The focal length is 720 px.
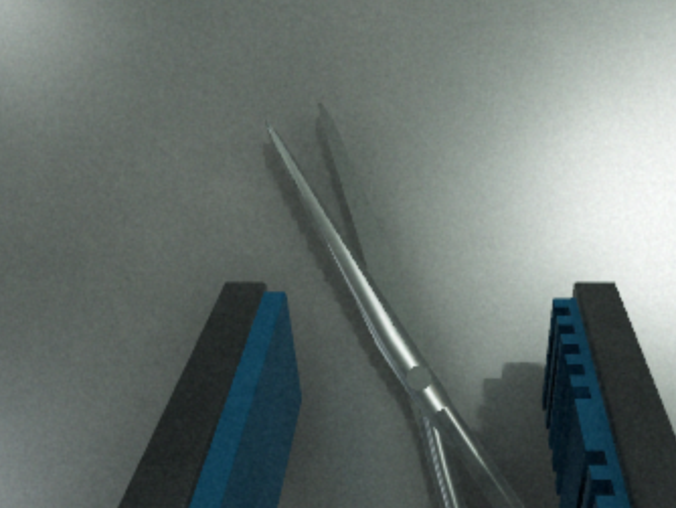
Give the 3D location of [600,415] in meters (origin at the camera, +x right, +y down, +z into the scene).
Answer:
(0.030, 0.019, 0.079)

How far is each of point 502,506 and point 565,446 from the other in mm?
24

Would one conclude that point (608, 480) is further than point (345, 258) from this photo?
No

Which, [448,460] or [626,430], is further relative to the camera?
[448,460]

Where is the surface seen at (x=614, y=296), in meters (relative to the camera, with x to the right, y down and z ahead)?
(0.038, 0.006, 0.095)

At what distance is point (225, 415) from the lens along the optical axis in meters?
0.08

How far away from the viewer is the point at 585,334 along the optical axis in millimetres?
90

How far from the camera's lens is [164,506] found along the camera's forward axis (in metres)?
0.07

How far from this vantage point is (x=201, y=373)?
0.09 meters

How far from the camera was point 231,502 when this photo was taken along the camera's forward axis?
0.08 metres

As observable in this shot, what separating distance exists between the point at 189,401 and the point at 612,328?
5.3 cm

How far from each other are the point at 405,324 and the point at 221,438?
4.6 cm

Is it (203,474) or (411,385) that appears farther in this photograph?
(411,385)

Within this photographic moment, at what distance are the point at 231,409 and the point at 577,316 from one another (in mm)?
46

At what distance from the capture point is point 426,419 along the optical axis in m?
0.11

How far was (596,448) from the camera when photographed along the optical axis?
2.94 inches

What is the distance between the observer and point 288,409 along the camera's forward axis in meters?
0.10

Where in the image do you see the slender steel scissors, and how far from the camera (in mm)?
(375, 306), 119 mm
